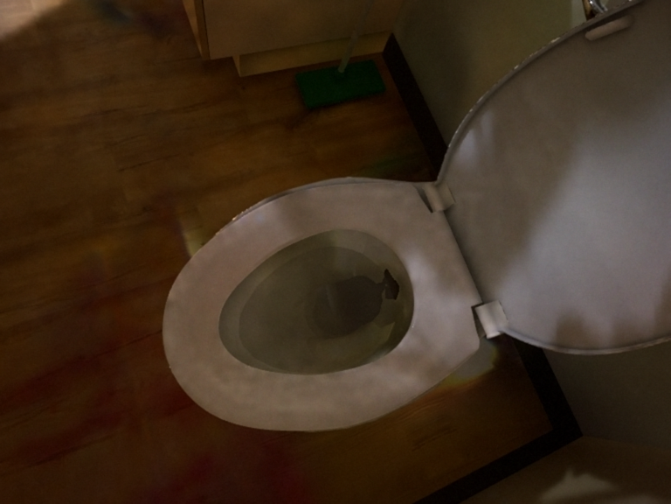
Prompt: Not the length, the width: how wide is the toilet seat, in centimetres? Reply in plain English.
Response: roughly 44.3 cm

